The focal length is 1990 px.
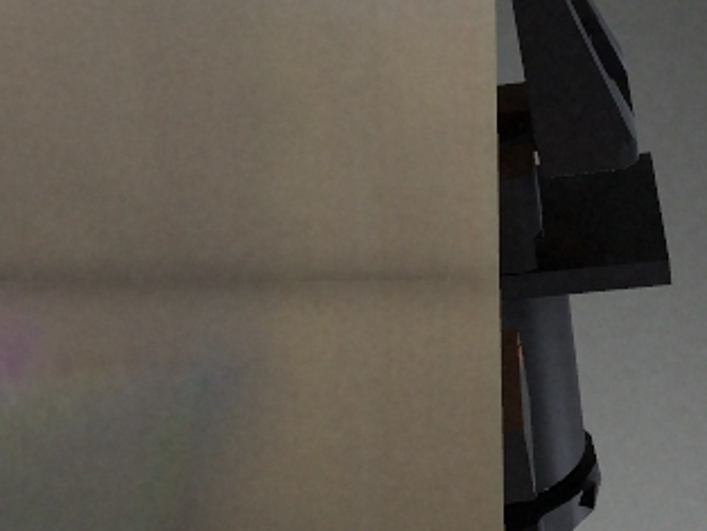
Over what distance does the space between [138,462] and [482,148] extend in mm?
25

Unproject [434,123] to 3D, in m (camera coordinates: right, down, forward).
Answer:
(0.004, -0.008, 0.106)

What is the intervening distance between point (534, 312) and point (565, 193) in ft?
0.117

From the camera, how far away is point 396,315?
0.364 ft

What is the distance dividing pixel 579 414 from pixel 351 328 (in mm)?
364

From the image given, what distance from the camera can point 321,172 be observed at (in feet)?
0.355

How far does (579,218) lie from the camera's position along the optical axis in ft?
1.481

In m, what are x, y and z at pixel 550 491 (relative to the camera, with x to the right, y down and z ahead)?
(0.046, 0.052, 0.466)

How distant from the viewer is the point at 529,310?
1.457 feet

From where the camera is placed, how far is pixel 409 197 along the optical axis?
4.28 inches

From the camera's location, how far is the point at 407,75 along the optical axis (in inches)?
4.11

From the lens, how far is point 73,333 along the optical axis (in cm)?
11.3

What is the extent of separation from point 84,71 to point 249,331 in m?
0.017

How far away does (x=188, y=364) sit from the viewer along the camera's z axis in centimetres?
11.1

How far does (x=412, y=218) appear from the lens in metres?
0.109

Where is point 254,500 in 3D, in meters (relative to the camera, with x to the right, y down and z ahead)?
(-0.005, 0.013, 0.108)
